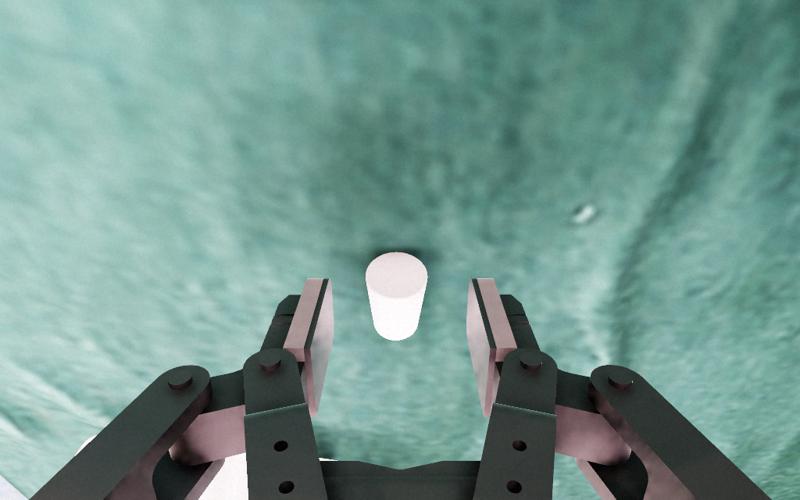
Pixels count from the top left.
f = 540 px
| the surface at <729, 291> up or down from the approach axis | down |
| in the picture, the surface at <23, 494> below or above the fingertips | below |
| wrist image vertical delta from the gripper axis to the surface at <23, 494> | 17 centimeters down |
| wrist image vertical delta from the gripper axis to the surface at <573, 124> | 5 centimeters up |
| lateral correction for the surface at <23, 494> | left |
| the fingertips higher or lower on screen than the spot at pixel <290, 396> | higher |
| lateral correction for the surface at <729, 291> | 12 centimeters to the right |
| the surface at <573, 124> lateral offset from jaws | 5 centimeters to the right |
